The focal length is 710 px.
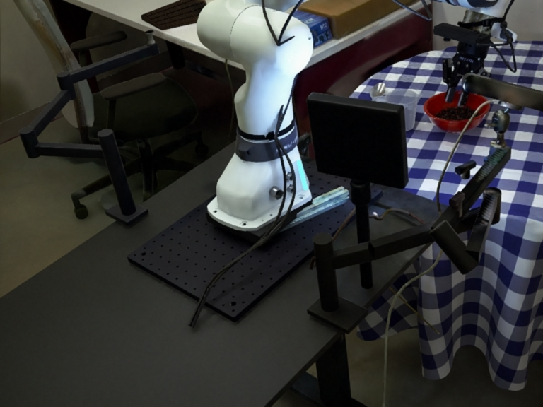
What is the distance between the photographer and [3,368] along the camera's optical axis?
1.239 meters

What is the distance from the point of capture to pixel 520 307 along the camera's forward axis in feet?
5.189

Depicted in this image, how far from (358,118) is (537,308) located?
83.4 centimetres

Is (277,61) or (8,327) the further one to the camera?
(8,327)

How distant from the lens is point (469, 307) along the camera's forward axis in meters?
1.738

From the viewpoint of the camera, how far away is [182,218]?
1504 millimetres

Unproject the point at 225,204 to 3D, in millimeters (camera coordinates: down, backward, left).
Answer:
(2, -1401, 90)

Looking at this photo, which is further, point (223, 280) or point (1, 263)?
point (1, 263)

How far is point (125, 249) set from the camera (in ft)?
4.821

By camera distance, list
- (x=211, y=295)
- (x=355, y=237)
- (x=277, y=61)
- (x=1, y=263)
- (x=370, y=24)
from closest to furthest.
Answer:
(x=277, y=61), (x=211, y=295), (x=355, y=237), (x=370, y=24), (x=1, y=263)

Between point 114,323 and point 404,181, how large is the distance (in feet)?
1.912

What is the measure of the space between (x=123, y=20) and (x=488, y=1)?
165.5 cm

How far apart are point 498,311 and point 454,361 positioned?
1.860 ft

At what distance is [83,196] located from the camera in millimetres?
2993

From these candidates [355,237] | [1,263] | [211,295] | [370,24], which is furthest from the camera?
[1,263]

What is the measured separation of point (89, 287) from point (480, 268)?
87.2cm

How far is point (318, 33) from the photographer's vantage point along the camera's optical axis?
235.4cm

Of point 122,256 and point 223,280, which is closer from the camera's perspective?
point 223,280

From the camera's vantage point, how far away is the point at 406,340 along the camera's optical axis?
2.244 metres

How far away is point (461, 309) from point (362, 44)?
107.6 cm

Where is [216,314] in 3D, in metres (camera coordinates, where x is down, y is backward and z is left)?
(0.200, -1.277, 0.098)

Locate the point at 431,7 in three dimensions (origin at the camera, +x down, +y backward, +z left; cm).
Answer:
(-72.2, -262.0, -58.9)

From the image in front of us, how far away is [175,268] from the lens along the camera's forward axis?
1.372 meters
